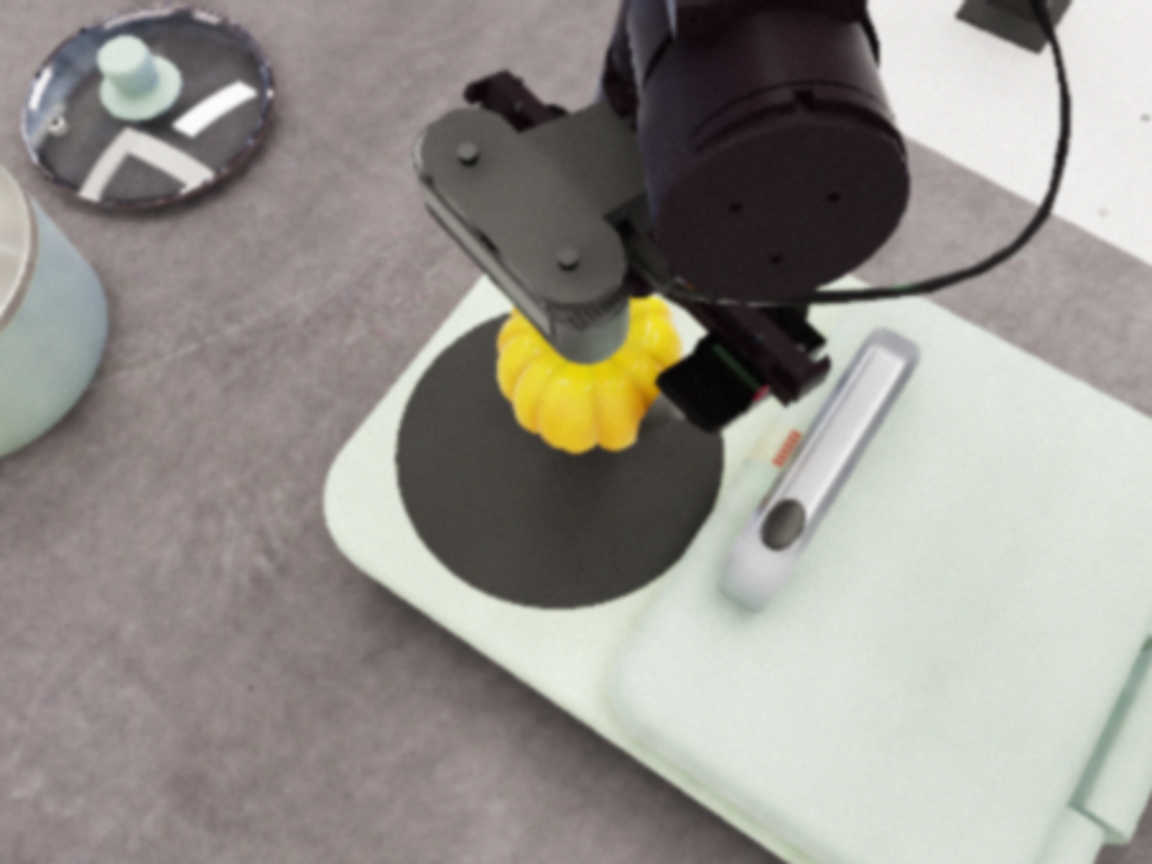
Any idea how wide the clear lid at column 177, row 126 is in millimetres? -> Roughly 158mm.
